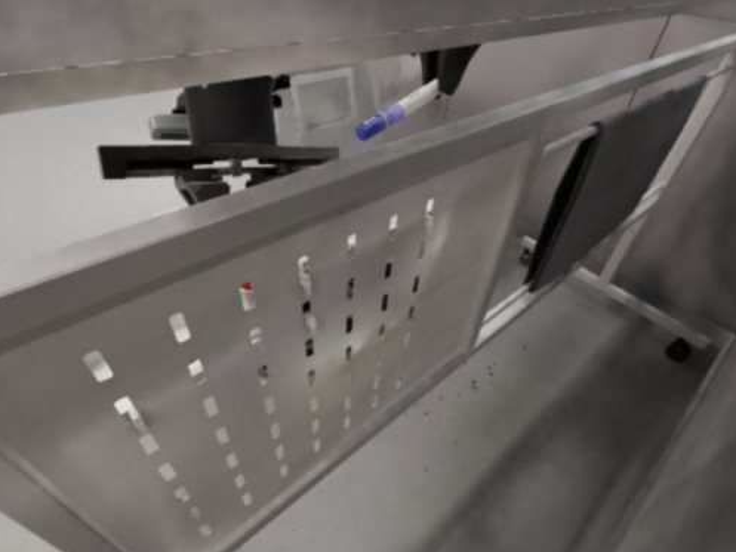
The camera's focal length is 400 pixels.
Tell me the distance from the viewpoint to pixel <576, 77>. In cm, please. No need to be exact. Write numbers in words.
one hundred nine centimetres

What's the depth to the marker near <419, 99>? In cm, please. No need to be exact. Write numbers in words.
forty-two centimetres

camera to the grey cloth near <578, 206> distance pls
In cm, please. No need to be exact. Write numbers in words.
fifty-four centimetres

How far back from the lens is pixel <554, 332>? In cm, please. No need to be exact. Write numbers in words.
one hundred thirteen centimetres

i need the depth for pixel <538, 101>
In cm, please. No need to be exact. Write numbers in words.
thirty-four centimetres

Give me the range from the camera to pixel <160, 76>. In cm, please. No need to be exact. Write numbers in words.
seventeen centimetres

Please give distance of the grey cloth near <578, 206> from pixel <567, 375>. In cm, please. No need to be exact. Write numbers in words.
sixty-four centimetres

